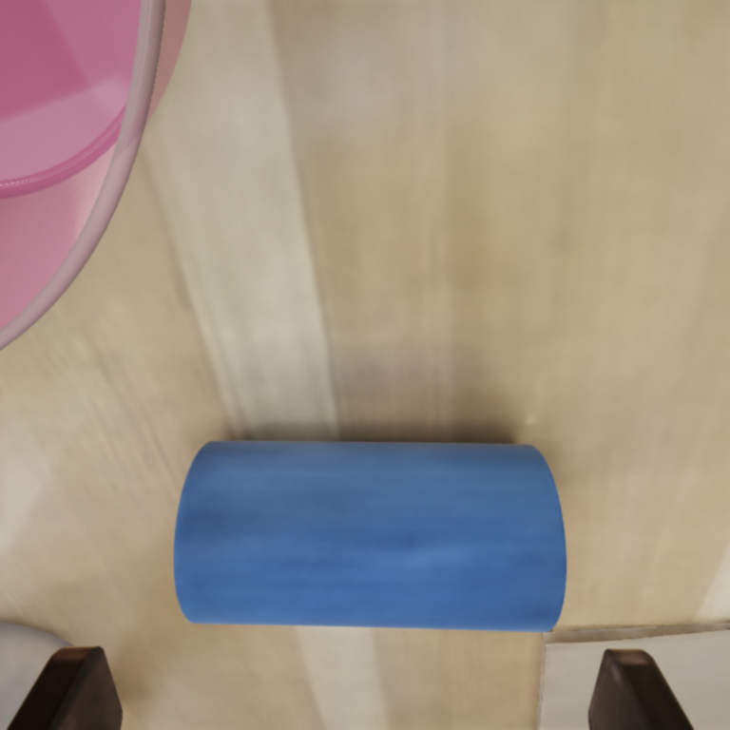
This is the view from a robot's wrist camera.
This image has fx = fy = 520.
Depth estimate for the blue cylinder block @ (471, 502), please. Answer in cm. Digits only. 10.2
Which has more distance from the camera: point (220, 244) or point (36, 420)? point (36, 420)
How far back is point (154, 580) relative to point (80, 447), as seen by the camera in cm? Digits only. 3.0
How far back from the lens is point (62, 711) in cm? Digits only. 7.7
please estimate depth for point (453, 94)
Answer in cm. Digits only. 8.7
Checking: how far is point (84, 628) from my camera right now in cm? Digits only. 18.0
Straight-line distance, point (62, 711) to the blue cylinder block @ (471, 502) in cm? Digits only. 7.5
